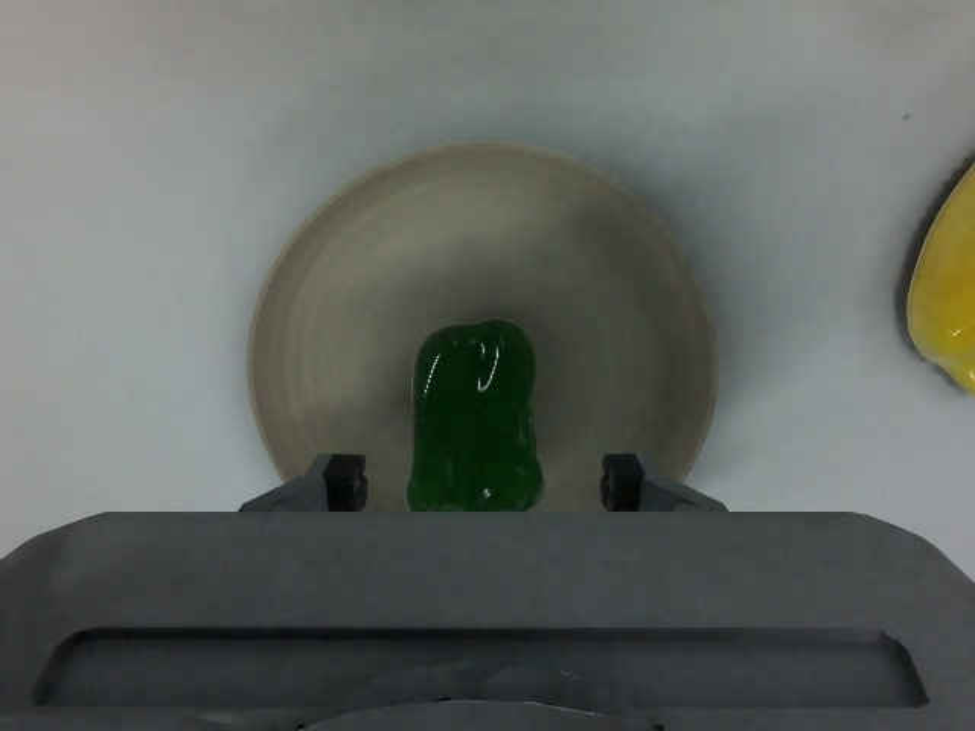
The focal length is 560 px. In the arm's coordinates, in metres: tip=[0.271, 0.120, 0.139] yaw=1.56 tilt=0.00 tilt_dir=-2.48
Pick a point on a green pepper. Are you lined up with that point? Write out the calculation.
Green pepper: pixel (483, 443)
Spot straight below the gripper: (485, 405)
Gap right in the picture ≈ -0.001 m
Gap up in the picture ≈ -0.017 m
Picture right, in the arm's axes = (cos(yaw), sin(yaw)) = (cos(1.56), sin(1.56)) = (0.011, 1.000)
Picture up, in the arm's axes = (-sin(yaw), cos(yaw)) = (-1.000, 0.011)
Move = gap right · picture right + gap up · picture up = -0.001 · (0.011, 1.000) + (-0.017) · (-1.000, 0.011) = (0.017, -0.001) m
New position = tip + move = (0.271, 0.120) + (0.017, -0.001) = (0.288, 0.119) m
Distance to move = √(0.017² + (-0.001)²) = 0.017 m
Lined up (within 0.02 m)? 0.017 < 0.02, so yes
